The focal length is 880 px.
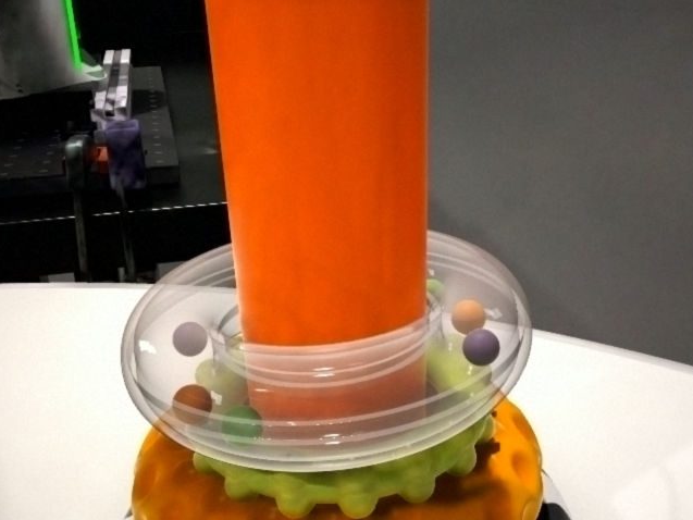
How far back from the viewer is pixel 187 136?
0.751 metres

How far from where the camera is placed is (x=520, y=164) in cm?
162.6

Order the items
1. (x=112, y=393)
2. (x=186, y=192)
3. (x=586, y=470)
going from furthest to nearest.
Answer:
(x=186, y=192) > (x=112, y=393) > (x=586, y=470)

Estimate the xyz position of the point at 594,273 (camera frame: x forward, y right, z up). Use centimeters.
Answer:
(160.5, 45.3, -2.5)

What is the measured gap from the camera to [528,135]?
1598 mm

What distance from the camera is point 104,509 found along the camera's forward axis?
0.797 feet

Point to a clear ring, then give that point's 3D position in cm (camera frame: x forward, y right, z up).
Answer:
(194,338), at (16.0, -2.7, -1.4)

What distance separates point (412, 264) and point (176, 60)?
1.058 meters

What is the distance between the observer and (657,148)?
4.808 feet

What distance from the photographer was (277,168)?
15.0 cm

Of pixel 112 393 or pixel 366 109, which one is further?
pixel 112 393

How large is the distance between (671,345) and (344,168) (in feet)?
5.028

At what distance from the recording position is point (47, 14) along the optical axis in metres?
0.668

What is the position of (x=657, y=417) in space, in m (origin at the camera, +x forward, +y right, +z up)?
(0.277, 0.098, -0.050)

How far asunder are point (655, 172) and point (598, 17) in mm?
275

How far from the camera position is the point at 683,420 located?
0.901 ft

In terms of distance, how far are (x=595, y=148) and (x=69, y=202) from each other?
1140mm

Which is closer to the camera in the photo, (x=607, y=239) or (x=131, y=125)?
(x=131, y=125)
